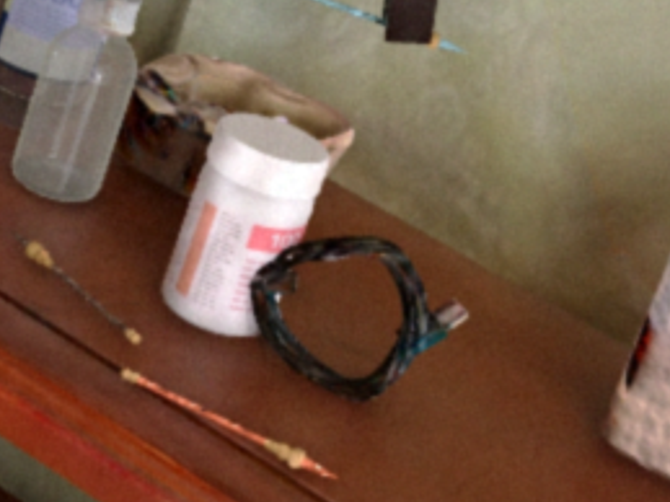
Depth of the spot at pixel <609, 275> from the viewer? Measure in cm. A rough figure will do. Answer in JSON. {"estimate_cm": 115}
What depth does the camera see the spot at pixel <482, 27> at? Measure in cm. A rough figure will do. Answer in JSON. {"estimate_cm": 117}
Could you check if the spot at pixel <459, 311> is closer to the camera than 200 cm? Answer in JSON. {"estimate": true}
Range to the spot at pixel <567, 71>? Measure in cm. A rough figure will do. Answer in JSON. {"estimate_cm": 115}
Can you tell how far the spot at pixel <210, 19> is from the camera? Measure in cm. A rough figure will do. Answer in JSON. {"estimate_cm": 125}
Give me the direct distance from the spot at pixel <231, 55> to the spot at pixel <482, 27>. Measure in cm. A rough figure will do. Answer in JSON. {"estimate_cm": 16}
